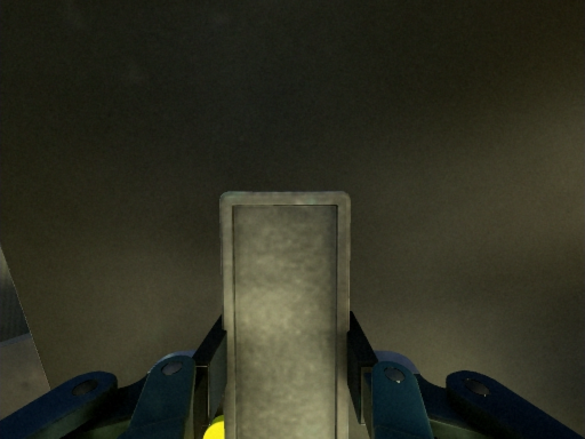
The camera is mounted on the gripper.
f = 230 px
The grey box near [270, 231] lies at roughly 9.0 cm from the camera.
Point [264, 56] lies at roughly 19.0 cm from the camera.
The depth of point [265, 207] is 8.9 cm.
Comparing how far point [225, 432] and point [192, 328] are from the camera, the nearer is point [225, 432].
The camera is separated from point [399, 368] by 6.6 cm.
